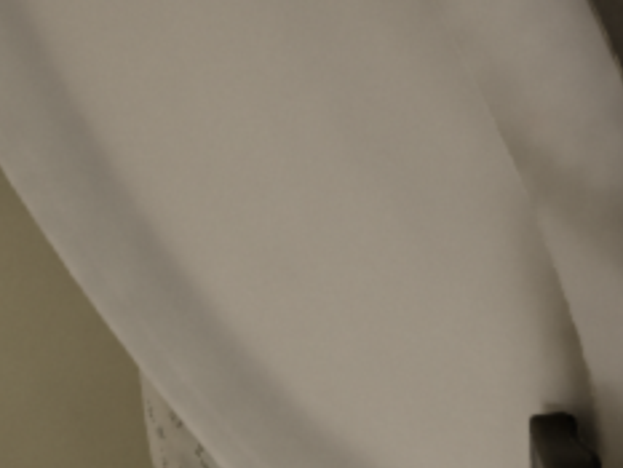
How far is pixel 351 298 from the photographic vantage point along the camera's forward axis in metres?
0.205

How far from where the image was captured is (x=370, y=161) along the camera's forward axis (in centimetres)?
16.8

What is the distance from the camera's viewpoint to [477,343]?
171 millimetres

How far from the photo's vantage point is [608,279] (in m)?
0.098

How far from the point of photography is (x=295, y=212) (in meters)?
0.204

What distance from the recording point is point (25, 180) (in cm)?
30.2

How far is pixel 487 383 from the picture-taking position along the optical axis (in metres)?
0.176

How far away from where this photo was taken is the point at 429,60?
139 mm

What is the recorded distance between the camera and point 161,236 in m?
0.289
